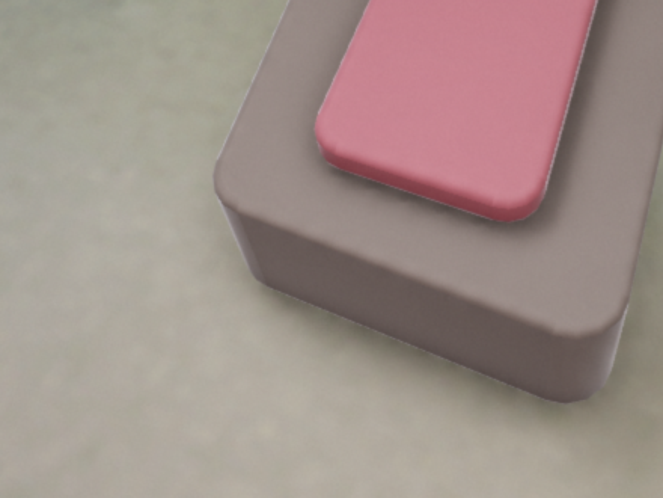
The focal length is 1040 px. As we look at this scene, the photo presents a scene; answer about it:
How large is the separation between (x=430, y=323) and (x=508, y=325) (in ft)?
0.098

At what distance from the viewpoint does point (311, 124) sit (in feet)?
0.981

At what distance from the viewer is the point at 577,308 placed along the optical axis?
0.259 metres

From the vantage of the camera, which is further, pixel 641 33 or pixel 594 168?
pixel 641 33

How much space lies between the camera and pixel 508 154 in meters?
0.270

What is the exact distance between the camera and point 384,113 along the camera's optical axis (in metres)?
0.282

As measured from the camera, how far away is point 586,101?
11.41 inches

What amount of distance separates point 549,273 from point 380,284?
47 mm

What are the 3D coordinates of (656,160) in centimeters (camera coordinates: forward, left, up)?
(27.9, -8.7, 2.4)

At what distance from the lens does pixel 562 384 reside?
284mm

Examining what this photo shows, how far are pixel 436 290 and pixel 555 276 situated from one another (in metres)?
0.031

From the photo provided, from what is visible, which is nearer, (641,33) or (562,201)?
(562,201)

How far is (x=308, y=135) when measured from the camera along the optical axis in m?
0.297

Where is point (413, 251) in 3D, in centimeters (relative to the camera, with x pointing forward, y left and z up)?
(27.4, -2.2, -0.1)

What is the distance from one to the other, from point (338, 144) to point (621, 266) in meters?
0.081

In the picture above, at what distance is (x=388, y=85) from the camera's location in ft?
0.941
